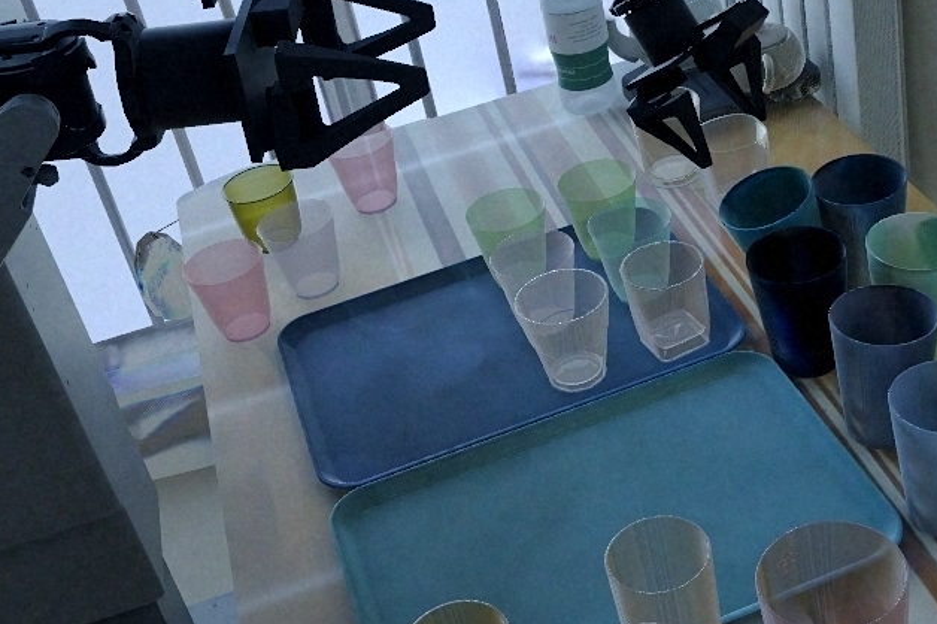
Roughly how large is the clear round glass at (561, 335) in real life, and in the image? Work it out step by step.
Physical span ≈ 10.1 cm
Opposite edges: (561, 268), (561, 390)
Apparent span = 390 - 268 = 122 px
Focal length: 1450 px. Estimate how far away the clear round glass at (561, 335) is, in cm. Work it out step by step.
Depth = focal length · physical span / apparent span = 1450 · 10.1 / 122 = 120.0 cm
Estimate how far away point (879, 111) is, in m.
1.482
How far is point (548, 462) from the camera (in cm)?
112.8
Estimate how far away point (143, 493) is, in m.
1.388
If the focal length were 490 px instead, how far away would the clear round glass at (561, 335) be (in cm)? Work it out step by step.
Depth = focal length · physical span / apparent span = 490 · 10.1 / 122 = 40.6 cm
